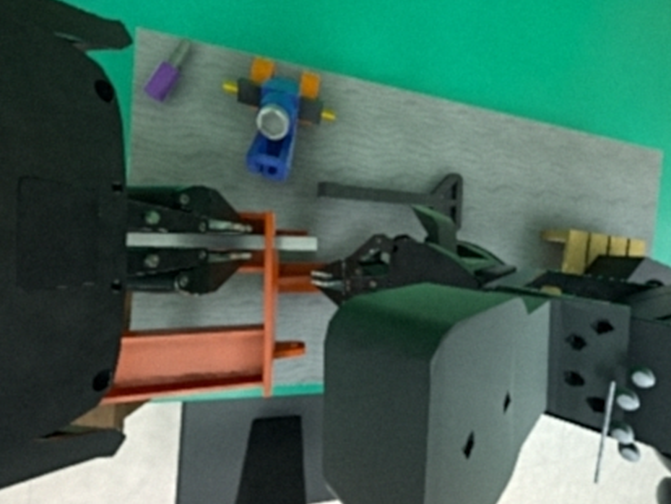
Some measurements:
Taken left-right from the claw, the pallet at (580,239) is located 314 mm to the right.
In tool coordinates, the vertical delta from the gripper's pointing axis to the pallet at (580,239) is 5 mm up.
The approach-axis offset between the TCP and the blue wheeled assembly at (275,91) is 37 mm.
The left/right displacement of the blue wheeled assembly at (275,91) relative to the tool tip is 16 mm to the right.
You point straight at the handle at (387,197) after moving 97 mm to the right and 45 mm up.
The alignment correction needed for the pin at (158,91) in the gripper frame is 87 mm to the left and 122 mm up.
In the pointing direction, the distance still to close between the jaws and the handle at (387,197) is 112 mm.
